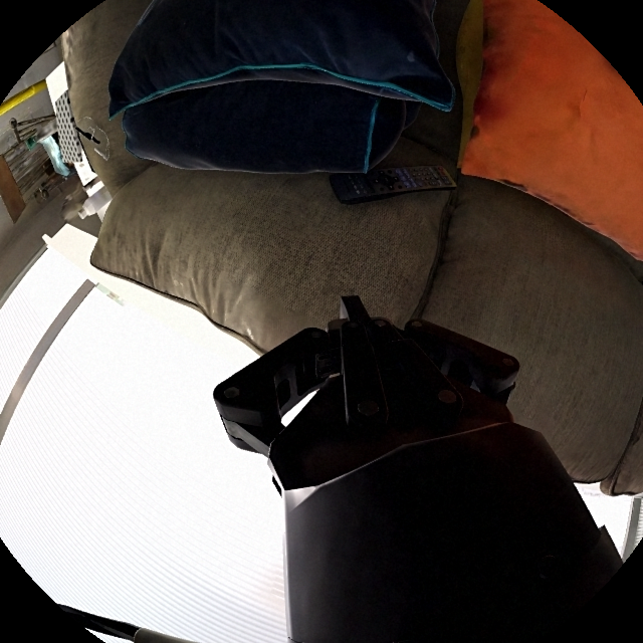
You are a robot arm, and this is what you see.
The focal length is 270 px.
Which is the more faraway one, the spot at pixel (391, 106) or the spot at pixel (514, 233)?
The spot at pixel (514, 233)
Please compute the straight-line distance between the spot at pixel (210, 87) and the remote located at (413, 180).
29.8 cm
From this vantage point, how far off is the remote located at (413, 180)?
32.6 cm
